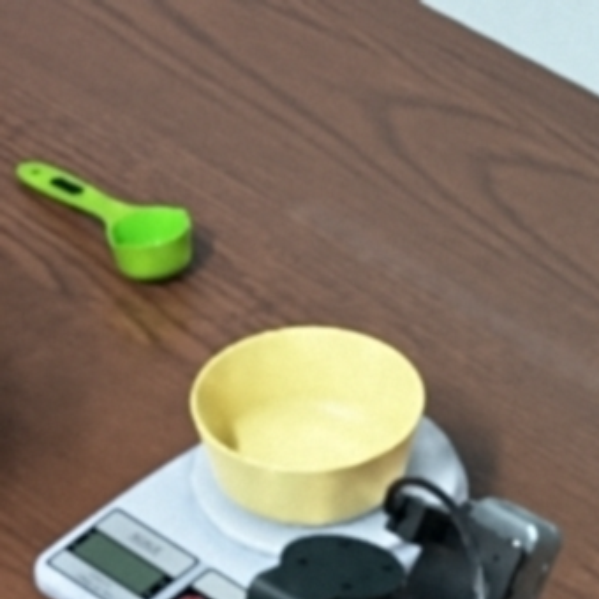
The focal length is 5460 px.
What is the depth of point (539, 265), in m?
3.074
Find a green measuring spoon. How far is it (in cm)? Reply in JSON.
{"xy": [147, 229], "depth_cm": 307.1}
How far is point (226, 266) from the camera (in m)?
3.067
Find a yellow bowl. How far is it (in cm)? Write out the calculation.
Pixel: (321, 451)
Opposite edges: (197, 426), (417, 426)
Apparent size = 417 − 197 = 220 px
Real size ≈ 11.4 cm
Distance from the camera = focal length × real size / apparent size = 5460 × 11.4 / 220 = 282.9 cm
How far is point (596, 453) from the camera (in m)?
2.943
